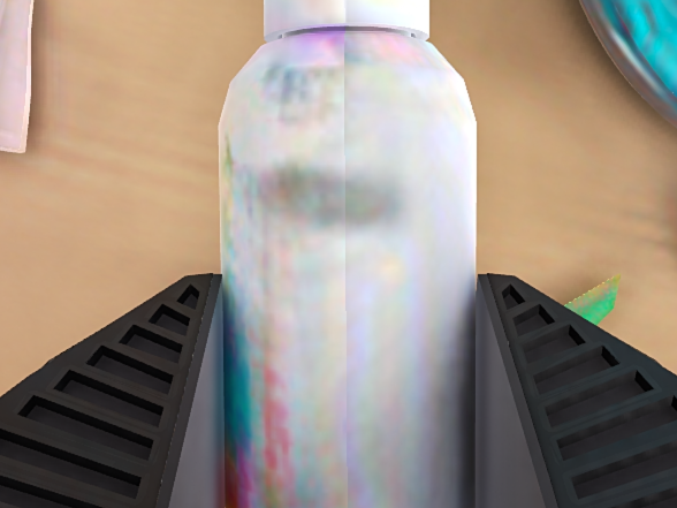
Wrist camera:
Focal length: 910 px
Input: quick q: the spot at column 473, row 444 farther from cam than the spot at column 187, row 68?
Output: No
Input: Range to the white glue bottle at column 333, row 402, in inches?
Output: Maybe 3.8 in.
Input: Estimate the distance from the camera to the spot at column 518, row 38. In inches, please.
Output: Somewhere near 7.3 in.
